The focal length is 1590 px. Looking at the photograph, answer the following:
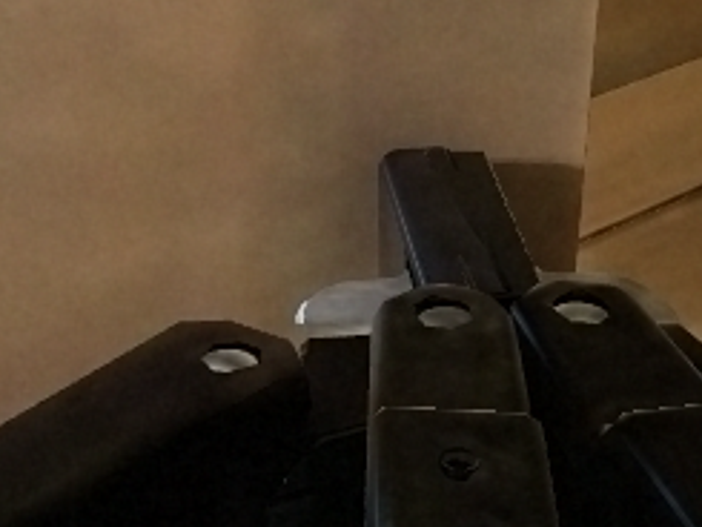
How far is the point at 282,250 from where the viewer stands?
0.564 ft

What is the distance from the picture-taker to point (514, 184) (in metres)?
0.196

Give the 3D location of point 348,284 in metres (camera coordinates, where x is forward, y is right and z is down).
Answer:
(0.150, 0.000, 0.002)

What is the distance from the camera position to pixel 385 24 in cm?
17.1

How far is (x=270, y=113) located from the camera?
0.537ft

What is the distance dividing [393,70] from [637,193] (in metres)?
0.381

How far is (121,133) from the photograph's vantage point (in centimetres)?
15.1

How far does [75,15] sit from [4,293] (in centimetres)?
2.7

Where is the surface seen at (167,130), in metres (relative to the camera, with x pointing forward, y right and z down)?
(0.155, -0.018, -0.013)

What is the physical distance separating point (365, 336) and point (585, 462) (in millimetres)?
29

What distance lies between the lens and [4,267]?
147 mm

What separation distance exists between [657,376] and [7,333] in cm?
6.2

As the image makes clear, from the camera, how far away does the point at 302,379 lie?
0.411ft

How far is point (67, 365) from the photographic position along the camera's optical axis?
0.156 meters

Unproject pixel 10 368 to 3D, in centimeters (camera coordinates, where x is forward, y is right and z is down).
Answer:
(15.2, -3.3, 1.0)

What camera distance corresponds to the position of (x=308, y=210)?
6.79 inches

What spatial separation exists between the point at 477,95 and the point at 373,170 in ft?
0.055

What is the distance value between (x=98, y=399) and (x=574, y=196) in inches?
3.89
